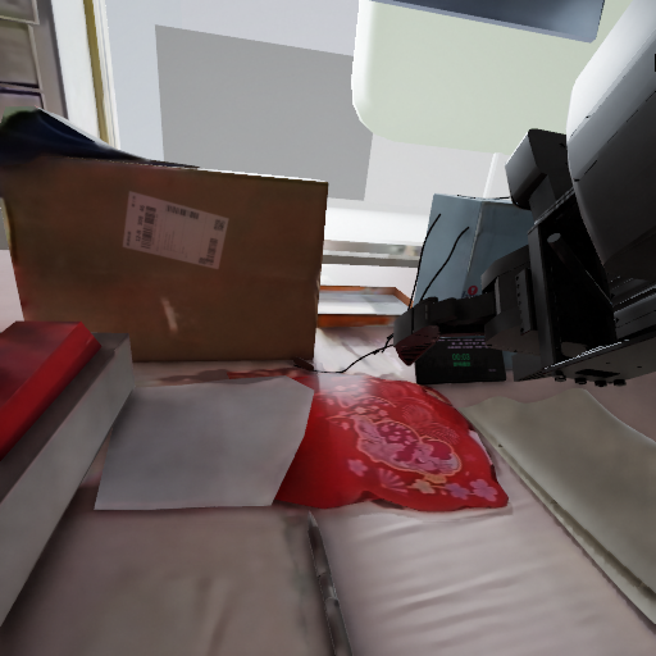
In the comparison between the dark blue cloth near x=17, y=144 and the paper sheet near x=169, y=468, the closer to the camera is the paper sheet.
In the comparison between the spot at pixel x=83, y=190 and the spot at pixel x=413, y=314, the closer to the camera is the spot at pixel x=413, y=314.
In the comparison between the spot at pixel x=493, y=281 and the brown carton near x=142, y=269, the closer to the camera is the spot at pixel x=493, y=281.
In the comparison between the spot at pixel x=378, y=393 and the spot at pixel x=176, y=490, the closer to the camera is the spot at pixel x=176, y=490.
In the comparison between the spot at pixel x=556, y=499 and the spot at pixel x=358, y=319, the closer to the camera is the spot at pixel x=556, y=499.
